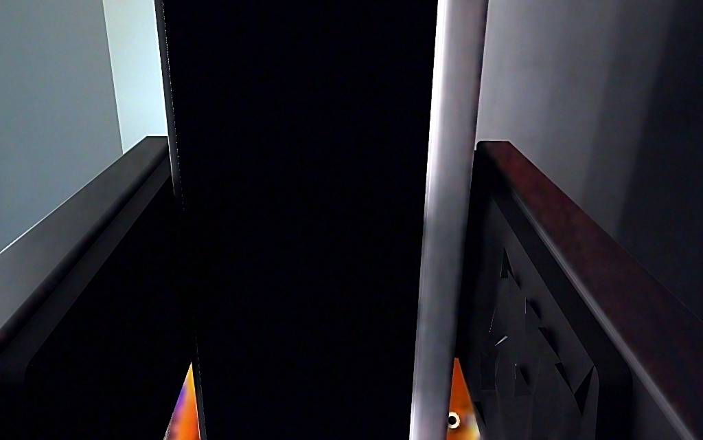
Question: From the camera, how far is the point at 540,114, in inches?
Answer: Somewhere near 9.6 in.

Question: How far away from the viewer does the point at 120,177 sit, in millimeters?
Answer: Somewhere near 60 mm.

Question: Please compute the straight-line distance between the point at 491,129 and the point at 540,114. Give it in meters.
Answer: Roughly 0.098 m.

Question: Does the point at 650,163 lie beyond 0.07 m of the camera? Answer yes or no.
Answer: Yes

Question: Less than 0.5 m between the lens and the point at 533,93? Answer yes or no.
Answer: Yes

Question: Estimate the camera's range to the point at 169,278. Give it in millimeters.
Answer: Its depth is about 62 mm.

